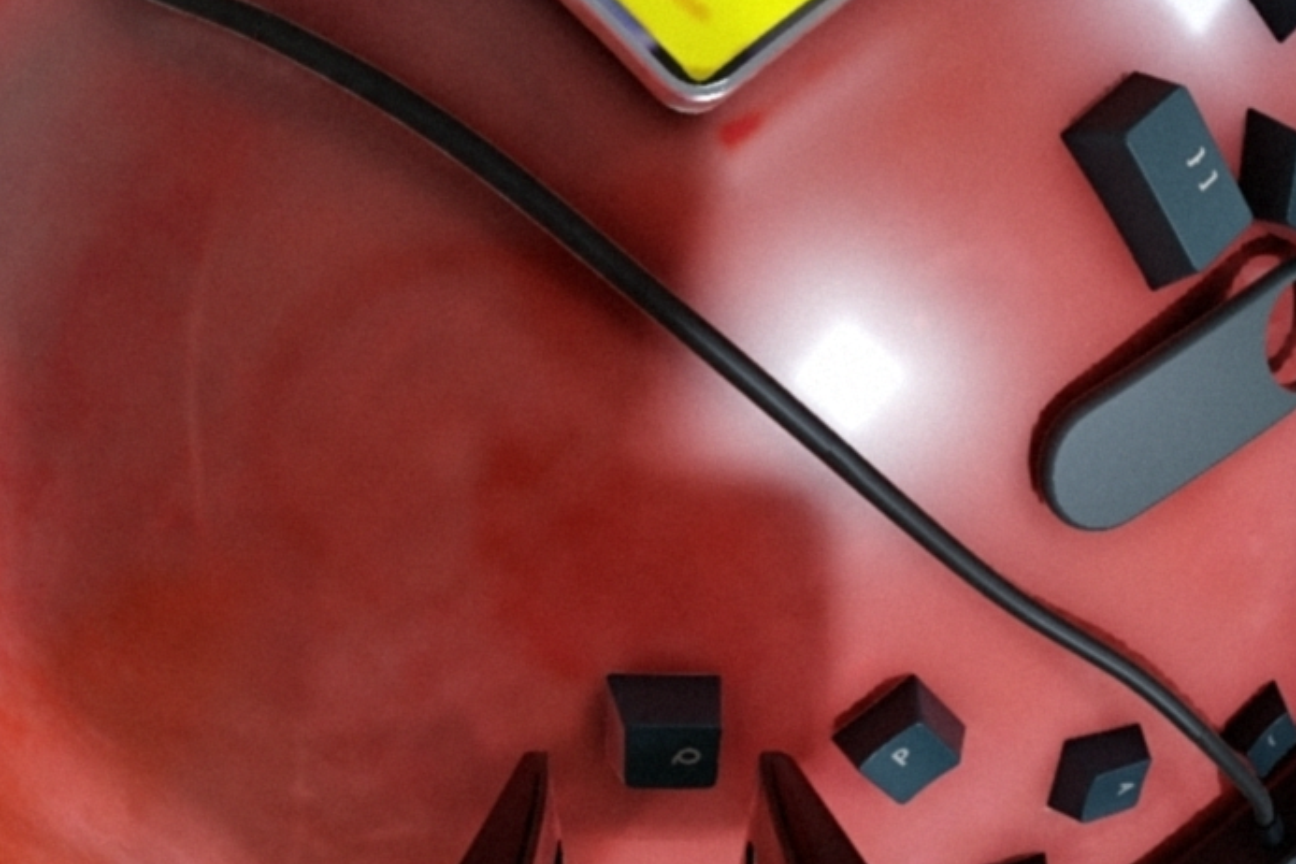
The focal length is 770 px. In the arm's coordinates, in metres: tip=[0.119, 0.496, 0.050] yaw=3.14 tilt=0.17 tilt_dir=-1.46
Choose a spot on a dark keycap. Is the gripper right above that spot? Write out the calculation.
Dark keycap: at (677, 711)
Going straight down, the gripper lands at: (649, 740)
Gap right in the image ≈ 0.004 m
Gap up in the image ≈ 0.003 m
Image right, in the arm's axes = (cos(yaw), sin(yaw)) = (cos(3.14), sin(3.14)) = (-1.000, 0.002)
Image up, in the arm's axes = (-sin(yaw), cos(yaw)) = (-0.002, -1.000)
Move = gap right × image right + gap up × image up = 0.004 × (-1.000, 0.002) + 0.003 × (-0.002, -1.000) = (-0.004, -0.003) m
Goal = tip + move = (0.119, 0.496) + (-0.004, -0.003) = (0.115, 0.493) m
Length of the move = √((-0.004)² + (-0.003)²) = 0.005 m
Lined up (within 0.02 m)? 0.005 < 0.02, so yes
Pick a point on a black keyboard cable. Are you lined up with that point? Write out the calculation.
Black keyboard cable: at (993, 586)
Going straight down, the gripper lands at: (649, 740)
Gap right in the image ≈ 0.052 m
Gap up in the image ≈ 0.022 m
Image right, in the arm's axes = (cos(yaw), sin(yaw)) = (cos(3.14), sin(3.14)) = (-1.000, 0.002)
Image up, in the arm's axes = (-sin(yaw), cos(yaw)) = (-0.002, -1.000)
Move = gap right × image right + gap up × image up = 0.052 × (-1.000, 0.002) + 0.022 × (-0.002, -1.000) = (-0.052, -0.022) m
Goal = tip + move = (0.119, 0.496) + (-0.052, -0.022) = (0.067, 0.474) m
Length of the move = √((-0.052)² + (-0.022)²) = 0.056 m
Lined up (within 0.02 m)? 0.056 ≥ 0.02, so no
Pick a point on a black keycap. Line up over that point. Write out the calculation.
Black keycap: at (898, 722)
Going straight down, the gripper lands at: (649, 740)
Gap right in the image ≈ 0.039 m
Gap up in the image ≈ 0.000 m
Image right, in the arm's axes = (cos(yaw), sin(yaw)) = (cos(3.14), sin(3.14)) = (-1.000, 0.002)
Image up, in the arm's axes = (-sin(yaw), cos(yaw)) = (-0.002, -1.000)
Move = gap right × image right + gap up × image up = 0.039 × (-1.000, 0.002) + 0.000 × (-0.002, -1.000) = (-0.039, 0.000) m
Goal = tip + move = (0.119, 0.496) + (-0.039, 0.000) = (0.080, 0.496) m
Length of the move = √((-0.039)² + 0.000²) = 0.039 m
Lined up before moving (within 0.02 m)? 0.039 ≥ 0.02, so no
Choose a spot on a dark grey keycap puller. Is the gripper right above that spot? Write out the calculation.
Dark grey keycap puller: at (1102, 432)
Going straight down, the gripper lands at: (649, 740)
Gap right in the image ≈ 0.064 m
Gap up in the image ≈ 0.048 m
Image right, in the arm's axes = (cos(yaw), sin(yaw)) = (cos(3.14), sin(3.14)) = (-1.000, 0.002)
Image up, in the arm's axes = (-sin(yaw), cos(yaw)) = (-0.002, -1.000)
Move = gap right × image right + gap up × image up = 0.064 × (-1.000, 0.002) + 0.048 × (-0.002, -1.000) = (-0.064, -0.048) m
Goal = tip + move = (0.119, 0.496) + (-0.064, -0.048) = (0.055, 0.448) m
Length of the move = √((-0.064)² + (-0.048)²) = 0.080 m
Lined up (within 0.02 m)? 0.080 ≥ 0.02, so no
